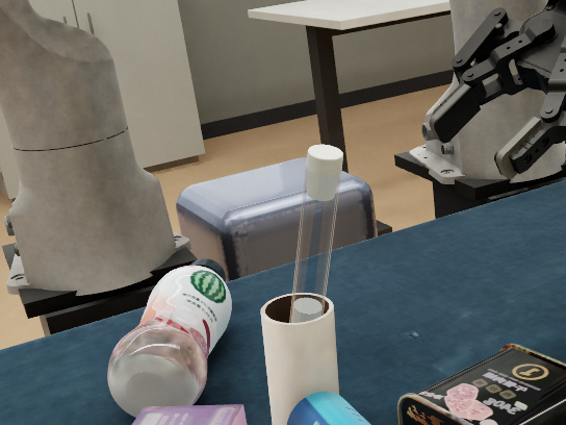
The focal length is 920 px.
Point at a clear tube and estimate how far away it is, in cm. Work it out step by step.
Position in the image: (317, 191)
Edge pixels: (297, 245), (331, 249)
Size in pixels = √((331 - 297)² + (249 - 245)²) = 34 px
Real size ≈ 2.0 cm
Distance = focal length · real size / size in pixels = 920 · 2.0 / 34 = 54.1 cm
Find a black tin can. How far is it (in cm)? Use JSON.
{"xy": [565, 409], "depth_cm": 53.9}
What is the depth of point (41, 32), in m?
0.807
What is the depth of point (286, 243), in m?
1.077
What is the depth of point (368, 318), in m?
0.792
